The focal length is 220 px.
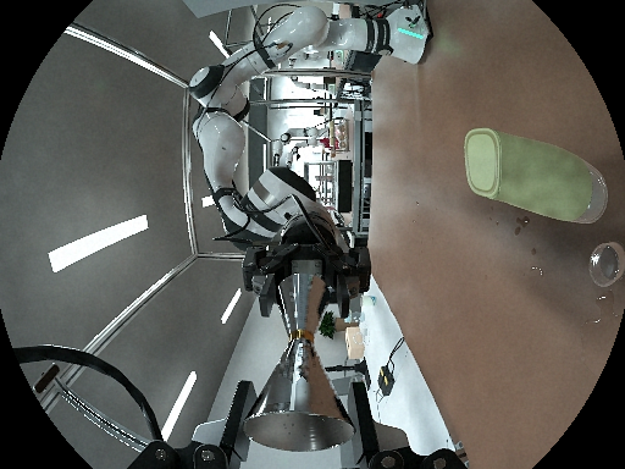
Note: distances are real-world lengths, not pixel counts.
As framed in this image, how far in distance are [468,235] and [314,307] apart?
43.7cm

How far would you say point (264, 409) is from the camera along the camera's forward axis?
0.06 m

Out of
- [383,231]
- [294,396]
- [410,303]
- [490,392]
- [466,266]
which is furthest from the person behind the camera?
[383,231]

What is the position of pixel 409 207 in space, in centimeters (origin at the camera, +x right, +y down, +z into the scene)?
(34.7, -9.8, 73.6)

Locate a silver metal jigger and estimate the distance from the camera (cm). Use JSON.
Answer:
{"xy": [278, 420], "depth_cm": 8.2}

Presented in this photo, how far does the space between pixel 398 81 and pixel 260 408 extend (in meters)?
1.00

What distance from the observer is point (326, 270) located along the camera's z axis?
21.9 centimetres

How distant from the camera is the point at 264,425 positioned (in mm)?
76

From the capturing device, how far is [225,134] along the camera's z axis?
0.43 metres

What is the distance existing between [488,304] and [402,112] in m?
0.73

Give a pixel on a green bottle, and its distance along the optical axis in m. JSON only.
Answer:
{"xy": [503, 158], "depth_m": 0.097}

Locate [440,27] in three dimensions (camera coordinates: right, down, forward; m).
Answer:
(0.346, -0.561, 0.336)

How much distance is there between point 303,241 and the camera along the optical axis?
0.27 metres

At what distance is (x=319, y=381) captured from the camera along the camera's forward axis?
7.9cm

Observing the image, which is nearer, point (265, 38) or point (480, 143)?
point (480, 143)

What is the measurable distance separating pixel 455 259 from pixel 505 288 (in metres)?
0.18

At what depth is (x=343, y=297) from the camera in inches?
6.13

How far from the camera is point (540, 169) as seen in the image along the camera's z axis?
0.300ft

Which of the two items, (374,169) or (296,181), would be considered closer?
(296,181)
